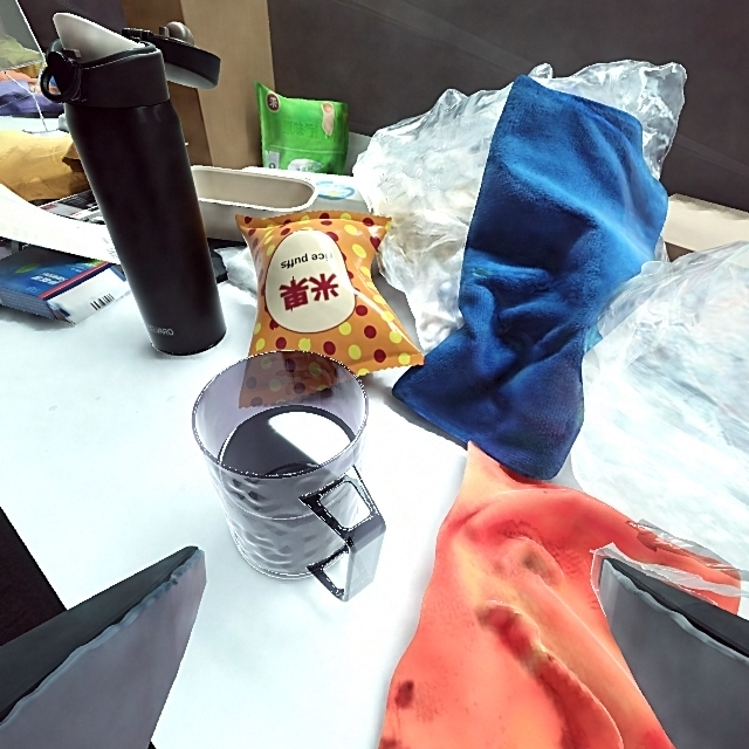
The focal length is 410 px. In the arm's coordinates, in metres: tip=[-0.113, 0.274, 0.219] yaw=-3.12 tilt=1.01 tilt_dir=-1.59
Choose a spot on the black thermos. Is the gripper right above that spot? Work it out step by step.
Black thermos: at (98, 95)
Where the gripper would land: (369, 703)
Offset right in the image ≈ -0.162 m
Offset up in the image ≈ 0.238 m
Image right, in the arm's axes = (cos(yaw), sin(yaw)) = (cos(-3.12), sin(-3.12)) = (-1.000, -0.022)
Image up, in the arm's axes = (-sin(yaw), cos(yaw)) = (0.022, -1.000)
Move = offset right × image right + offset up × image up = -0.162 × (-1.000, -0.022) + 0.238 × (0.022, -1.000) = (0.167, -0.234) m
New position = tip + move = (-0.113, 0.274) + (0.167, -0.234) = (0.054, 0.040) m
Length of the move = √(0.167² + (-0.234)²) = 0.287 m
Lined up (within 0.02 m)? 0.287 ≥ 0.02, so no
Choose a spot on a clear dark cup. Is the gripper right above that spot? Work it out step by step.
Clear dark cup: at (304, 457)
Where the gripper would land: (369, 703)
Offset right in the image ≈ -0.037 m
Offset up in the image ≈ 0.091 m
Image right, in the arm's axes = (cos(yaw), sin(yaw)) = (cos(-3.12), sin(-3.12)) = (-1.000, -0.022)
Image up, in the arm's axes = (-sin(yaw), cos(yaw)) = (0.022, -1.000)
Move = offset right × image right + offset up × image up = -0.037 × (-1.000, -0.022) + 0.091 × (0.022, -1.000) = (0.039, -0.090) m
New position = tip + move = (-0.113, 0.274) + (0.039, -0.090) = (-0.074, 0.184) m
Length of the move = √(0.039² + (-0.090)²) = 0.098 m
Lined up (within 0.02 m)? 0.098 ≥ 0.02, so no
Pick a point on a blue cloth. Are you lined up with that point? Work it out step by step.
Blue cloth: at (530, 322)
Where the gripper would land: (369, 703)
Offset right in the image ≈ 0.108 m
Offset up in the image ≈ 0.201 m
Image right, in the arm's axes = (cos(yaw), sin(yaw)) = (cos(-3.12), sin(-3.12)) = (-1.000, -0.022)
Image up, in the arm's axes = (-sin(yaw), cos(yaw)) = (0.022, -1.000)
Move = offset right × image right + offset up × image up = 0.108 × (-1.000, -0.022) + 0.201 × (0.022, -1.000) = (-0.104, -0.203) m
New position = tip + move = (-0.113, 0.274) + (-0.104, -0.203) = (-0.217, 0.071) m
Length of the move = √((-0.104)² + (-0.203)²) = 0.228 m
Lined up (within 0.02 m)? 0.228 ≥ 0.02, so no
